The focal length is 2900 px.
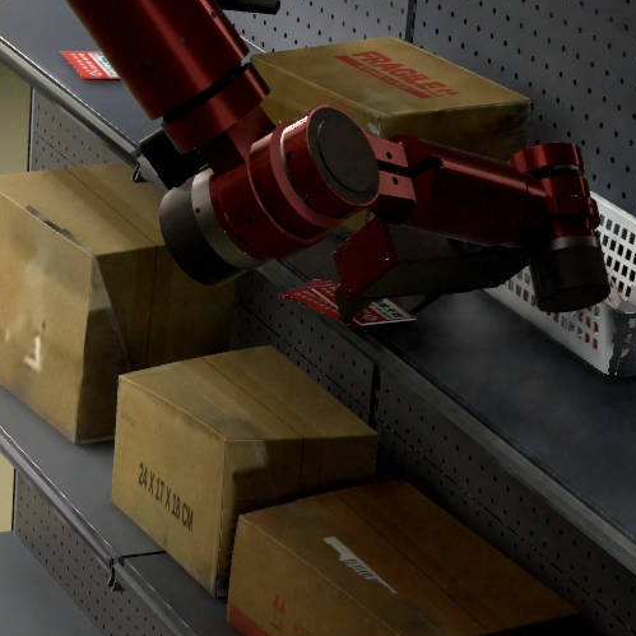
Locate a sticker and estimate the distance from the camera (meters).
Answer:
(318, 303), 2.461 meters

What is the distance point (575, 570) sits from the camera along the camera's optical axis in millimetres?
2730

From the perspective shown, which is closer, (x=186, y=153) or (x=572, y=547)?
(x=186, y=153)

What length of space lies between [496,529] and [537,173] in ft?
2.407

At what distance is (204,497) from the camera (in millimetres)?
2904

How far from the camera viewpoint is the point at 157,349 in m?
3.242

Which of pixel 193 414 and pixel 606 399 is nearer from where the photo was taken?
pixel 606 399

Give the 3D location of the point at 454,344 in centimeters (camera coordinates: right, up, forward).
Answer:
(11.4, -2.2, 242.8)

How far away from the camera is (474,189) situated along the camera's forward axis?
6.798ft

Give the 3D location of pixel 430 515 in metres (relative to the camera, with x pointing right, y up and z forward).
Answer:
(0.111, -0.195, 2.853)

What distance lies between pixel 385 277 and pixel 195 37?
0.395 metres

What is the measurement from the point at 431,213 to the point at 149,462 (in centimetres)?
102.0

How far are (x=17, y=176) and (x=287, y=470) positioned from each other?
64.9cm

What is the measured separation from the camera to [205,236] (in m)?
2.026

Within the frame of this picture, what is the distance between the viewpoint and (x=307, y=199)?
1980 millimetres

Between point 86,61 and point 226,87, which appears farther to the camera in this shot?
point 86,61

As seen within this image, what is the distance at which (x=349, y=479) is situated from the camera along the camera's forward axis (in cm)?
292.9

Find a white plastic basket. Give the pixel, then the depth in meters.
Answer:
(612,323), 2.364 meters

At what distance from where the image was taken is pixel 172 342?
3.250m
